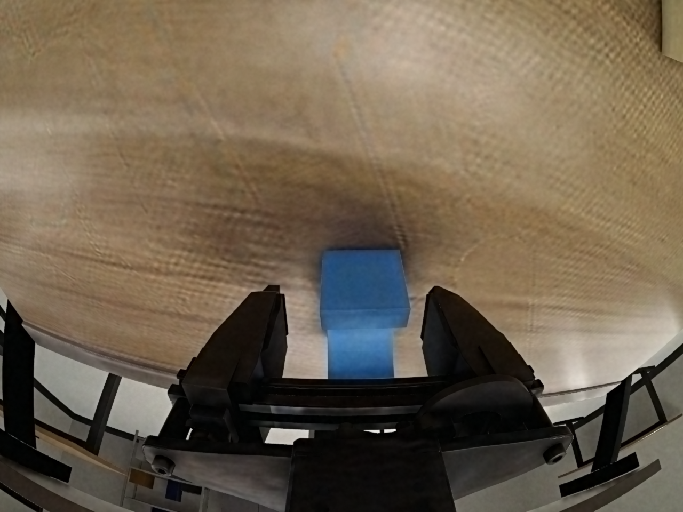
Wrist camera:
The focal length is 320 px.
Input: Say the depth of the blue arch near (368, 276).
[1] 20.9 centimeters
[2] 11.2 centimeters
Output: [2] 11.2 centimeters
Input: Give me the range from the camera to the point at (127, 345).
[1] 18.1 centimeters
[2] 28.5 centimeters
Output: [1] 18.1 centimeters
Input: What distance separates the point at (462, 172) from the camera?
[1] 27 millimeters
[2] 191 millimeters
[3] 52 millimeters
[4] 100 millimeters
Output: [4] 100 millimeters
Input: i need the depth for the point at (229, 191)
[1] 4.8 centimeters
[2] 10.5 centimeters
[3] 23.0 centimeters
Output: [2] 10.5 centimeters
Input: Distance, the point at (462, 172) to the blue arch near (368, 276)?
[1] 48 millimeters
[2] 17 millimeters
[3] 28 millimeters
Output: [1] 48 millimeters
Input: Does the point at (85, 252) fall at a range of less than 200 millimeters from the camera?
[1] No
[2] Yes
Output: [2] Yes
